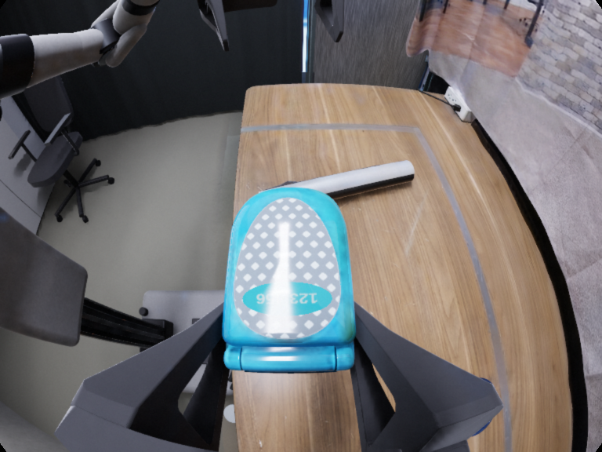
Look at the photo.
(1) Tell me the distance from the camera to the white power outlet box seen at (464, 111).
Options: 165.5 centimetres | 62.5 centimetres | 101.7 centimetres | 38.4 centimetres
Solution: 62.5 centimetres
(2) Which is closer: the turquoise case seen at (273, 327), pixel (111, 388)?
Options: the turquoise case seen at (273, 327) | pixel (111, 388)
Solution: pixel (111, 388)
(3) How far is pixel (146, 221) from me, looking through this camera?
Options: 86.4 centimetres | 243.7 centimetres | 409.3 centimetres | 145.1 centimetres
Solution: 145.1 centimetres
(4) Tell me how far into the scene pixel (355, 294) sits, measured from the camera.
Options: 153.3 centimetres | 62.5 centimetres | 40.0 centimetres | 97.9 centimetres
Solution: 40.0 centimetres
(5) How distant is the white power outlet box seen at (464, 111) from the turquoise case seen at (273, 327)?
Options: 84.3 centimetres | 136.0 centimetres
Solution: 84.3 centimetres
